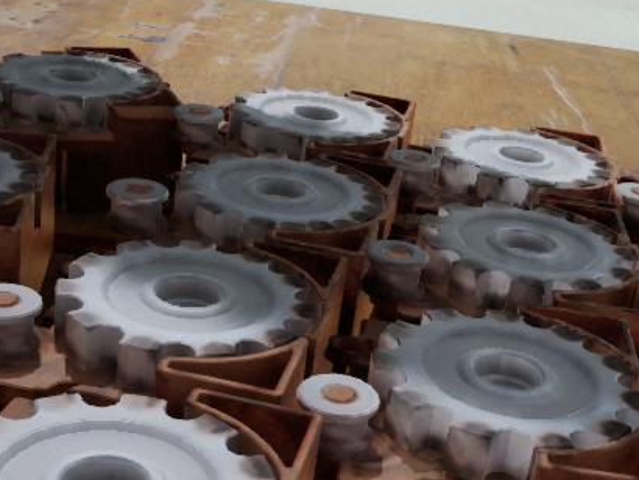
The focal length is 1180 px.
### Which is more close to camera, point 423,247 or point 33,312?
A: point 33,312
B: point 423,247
A

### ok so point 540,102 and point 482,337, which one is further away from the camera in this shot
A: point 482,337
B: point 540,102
B

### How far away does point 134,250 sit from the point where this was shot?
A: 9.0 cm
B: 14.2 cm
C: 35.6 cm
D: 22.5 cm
D

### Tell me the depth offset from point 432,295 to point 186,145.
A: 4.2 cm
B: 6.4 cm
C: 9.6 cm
B

